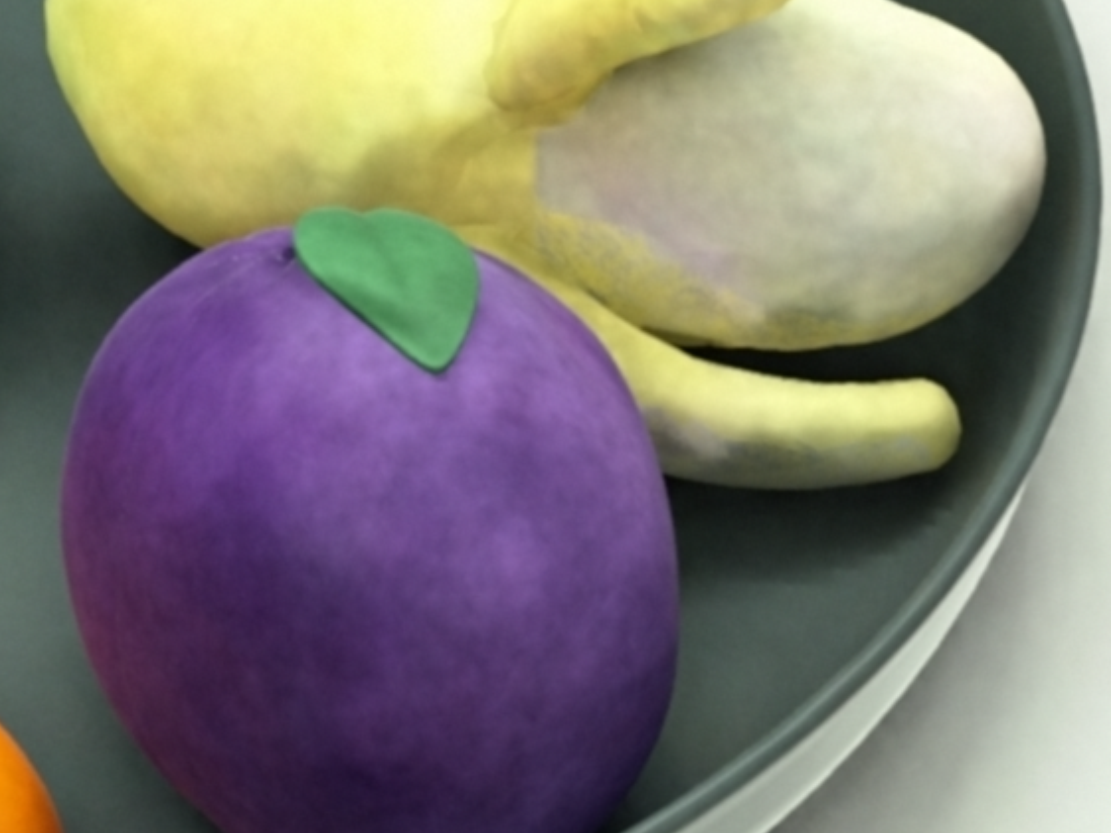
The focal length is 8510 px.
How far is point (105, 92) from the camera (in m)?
0.990
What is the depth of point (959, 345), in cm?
99.1
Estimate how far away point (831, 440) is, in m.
0.964
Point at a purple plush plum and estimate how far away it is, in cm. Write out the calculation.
Position in the image: (380, 622)
Opposite edges: (92, 671), (656, 459)
Apparent size = sqrt((656 - 92)**2 + (671 - 459)**2) = 603 px
Actual size ~ 6.8 cm
Distance = focal length * actual size / apparent size = 8510 * 6.8 / 603 = 96.0 cm
